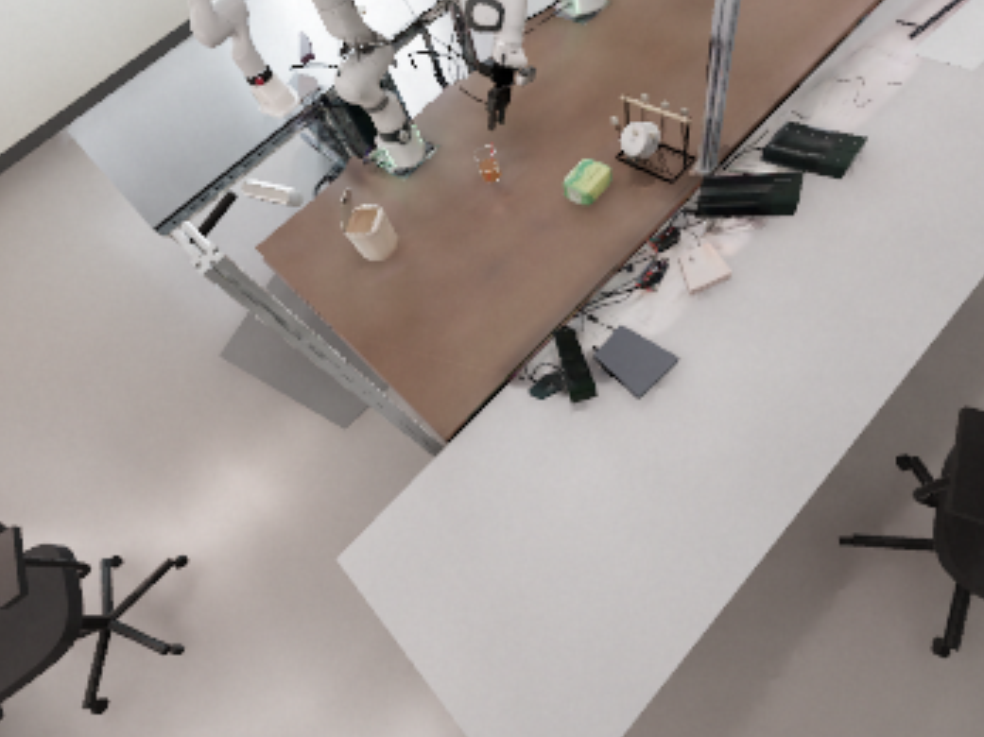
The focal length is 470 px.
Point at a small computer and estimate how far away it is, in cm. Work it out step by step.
Location: (625, 350)
Endpoints: (610, 334), (659, 379)
Span in the image = sqrt((659 - 610)**2 + (379 - 334)**2) = 67 px
True span ~ 18.4 cm
Distance = focal length * true span / span in the image = 470 * 18.4 / 67 = 129.1 cm
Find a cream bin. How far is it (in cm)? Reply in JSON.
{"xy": [375, 233], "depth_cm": 153.2}
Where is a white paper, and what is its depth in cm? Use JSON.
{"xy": [979, 35], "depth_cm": 149.1}
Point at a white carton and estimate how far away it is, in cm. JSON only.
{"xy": [699, 273], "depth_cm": 131.5}
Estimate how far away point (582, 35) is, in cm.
193.0
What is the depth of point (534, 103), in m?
1.817
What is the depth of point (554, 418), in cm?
126.0
